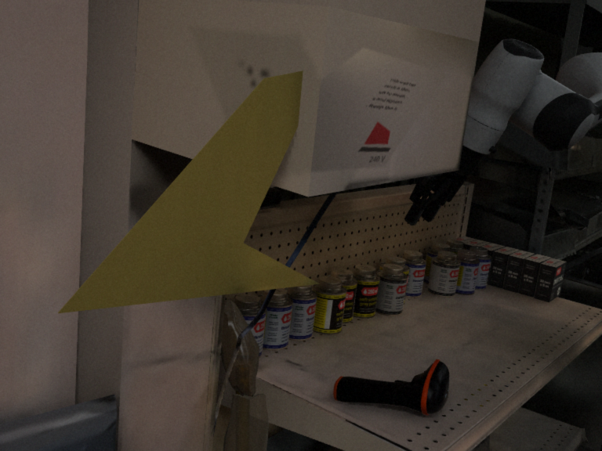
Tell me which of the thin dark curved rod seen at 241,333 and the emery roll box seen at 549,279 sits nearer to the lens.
The thin dark curved rod.
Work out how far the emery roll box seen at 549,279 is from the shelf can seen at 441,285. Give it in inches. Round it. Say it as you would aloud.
Eleven inches.
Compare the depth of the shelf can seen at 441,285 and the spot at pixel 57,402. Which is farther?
The shelf can seen at 441,285.
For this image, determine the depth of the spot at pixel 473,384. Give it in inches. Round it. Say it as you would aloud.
Forty-three inches.
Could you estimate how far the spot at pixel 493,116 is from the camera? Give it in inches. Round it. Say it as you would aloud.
Forty-two inches.
